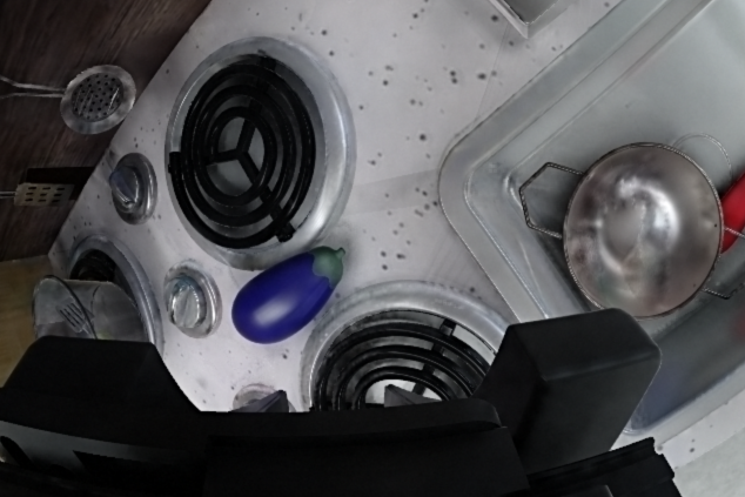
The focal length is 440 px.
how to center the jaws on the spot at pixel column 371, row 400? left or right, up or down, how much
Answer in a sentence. The move is 0.021 metres to the right and 0.055 metres down.
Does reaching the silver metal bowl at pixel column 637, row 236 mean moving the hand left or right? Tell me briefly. Right!
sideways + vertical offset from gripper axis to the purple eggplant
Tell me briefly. Roughly 0.032 metres to the left and 0.000 metres up.
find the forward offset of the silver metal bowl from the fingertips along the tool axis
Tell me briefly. 0.067 metres in the pointing direction.
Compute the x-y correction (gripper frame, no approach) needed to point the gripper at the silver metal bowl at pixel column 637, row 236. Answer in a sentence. It's 0.175 metres to the right and 0.023 metres up in the gripper's frame.
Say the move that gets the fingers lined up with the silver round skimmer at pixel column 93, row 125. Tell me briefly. 0.157 metres to the left and 0.067 metres up.
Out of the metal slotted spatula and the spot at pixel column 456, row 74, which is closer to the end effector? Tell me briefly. Closest is the spot at pixel column 456, row 74.
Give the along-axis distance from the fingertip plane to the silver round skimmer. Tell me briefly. 0.157 metres ahead.
